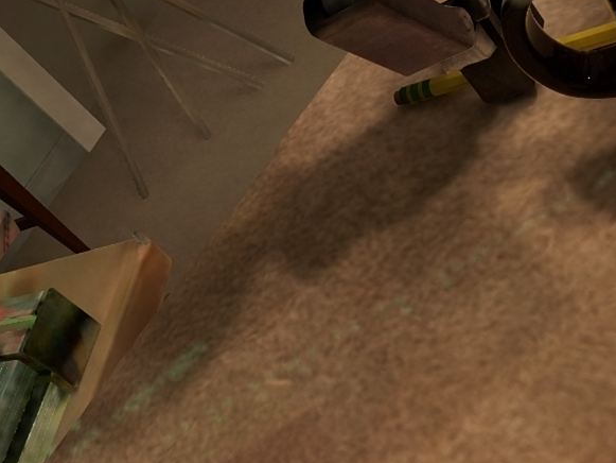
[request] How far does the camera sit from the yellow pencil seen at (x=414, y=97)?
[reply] 39.3 centimeters
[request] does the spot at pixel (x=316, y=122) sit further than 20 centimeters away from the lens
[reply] yes
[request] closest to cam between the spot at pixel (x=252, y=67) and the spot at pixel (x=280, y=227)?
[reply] the spot at pixel (x=280, y=227)
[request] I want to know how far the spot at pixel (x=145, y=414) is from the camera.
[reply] 37.0 centimeters
